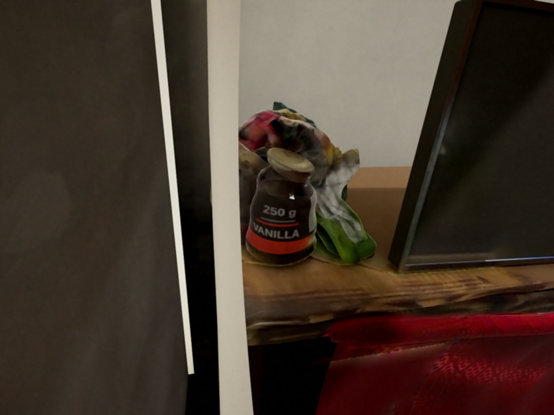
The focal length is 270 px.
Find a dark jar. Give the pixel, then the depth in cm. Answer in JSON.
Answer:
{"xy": [288, 206], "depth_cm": 31.4}

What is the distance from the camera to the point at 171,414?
751 mm

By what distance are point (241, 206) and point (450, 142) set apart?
10.28 inches

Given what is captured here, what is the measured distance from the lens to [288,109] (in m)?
0.498

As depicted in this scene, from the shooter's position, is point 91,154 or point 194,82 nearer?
point 91,154

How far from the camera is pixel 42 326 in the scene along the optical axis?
0.207 meters

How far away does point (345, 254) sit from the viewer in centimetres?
35.7

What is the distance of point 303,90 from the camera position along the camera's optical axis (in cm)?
63.0

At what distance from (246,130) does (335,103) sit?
387mm

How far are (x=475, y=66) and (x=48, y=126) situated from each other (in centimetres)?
39.1

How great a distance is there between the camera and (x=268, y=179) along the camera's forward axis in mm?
314

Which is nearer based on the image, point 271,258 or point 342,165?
point 271,258

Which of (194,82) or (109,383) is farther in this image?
(194,82)

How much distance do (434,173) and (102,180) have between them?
0.384 meters

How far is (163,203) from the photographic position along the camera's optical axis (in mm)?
691

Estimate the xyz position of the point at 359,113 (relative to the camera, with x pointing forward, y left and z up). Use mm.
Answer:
(683, -206, 237)

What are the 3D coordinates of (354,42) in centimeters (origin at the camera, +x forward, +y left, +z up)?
(60.4, -17.2, 36.7)

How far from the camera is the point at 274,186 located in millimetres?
310
